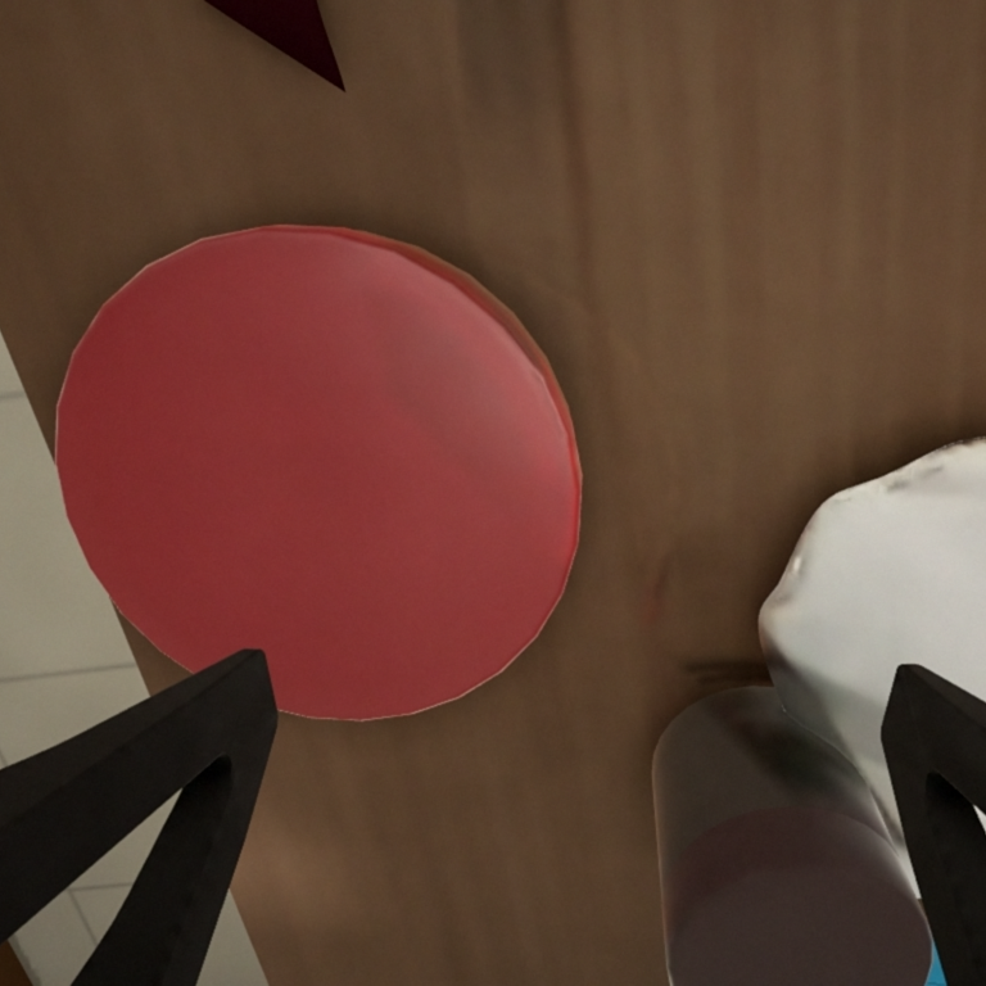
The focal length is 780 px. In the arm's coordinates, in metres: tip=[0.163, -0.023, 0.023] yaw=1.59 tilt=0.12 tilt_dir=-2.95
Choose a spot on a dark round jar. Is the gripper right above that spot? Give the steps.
Dark round jar: pixel (754, 752)
Where the gripper would land: (590, 491)
Error right in the picture ≈ 0.040 m
Error up in the picture ≈ -0.052 m
Picture right, in the arm's axes = (cos(yaw), sin(yaw)) = (cos(1.59), sin(1.59)) = (-0.019, 1.000)
Picture up, in the arm's axes = (-sin(yaw), cos(yaw)) = (-1.000, -0.019)
Move = error right * picture right + error up * picture up = 0.040 * (-0.019, 1.000) + (-0.052) * (-1.000, -0.019) = (0.051, 0.041) m
New position = tip + move = (0.163, -0.023) + (0.051, 0.041) = (0.214, 0.018) m
Distance to move = sqrt(0.051^2 + 0.041^2) = 0.065 m
Lined up (within 0.02 m)? 0.065 >= 0.02, so no
